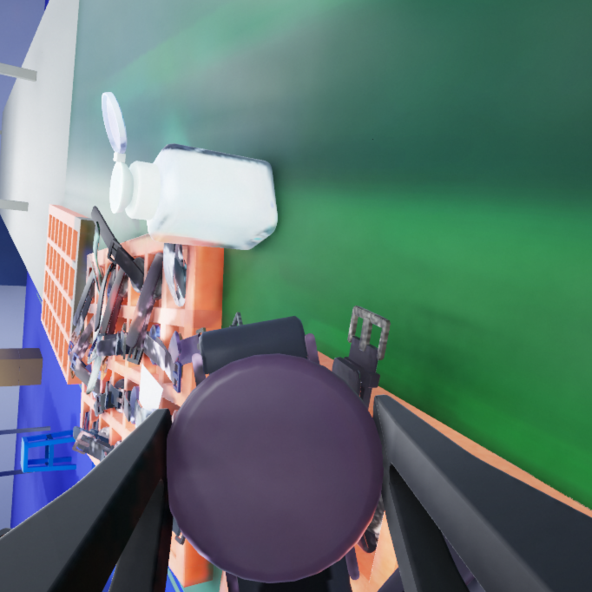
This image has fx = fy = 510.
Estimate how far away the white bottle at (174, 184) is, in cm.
36.3
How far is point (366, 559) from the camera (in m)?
0.264
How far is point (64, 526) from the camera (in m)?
0.065
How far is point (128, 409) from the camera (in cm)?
53.5
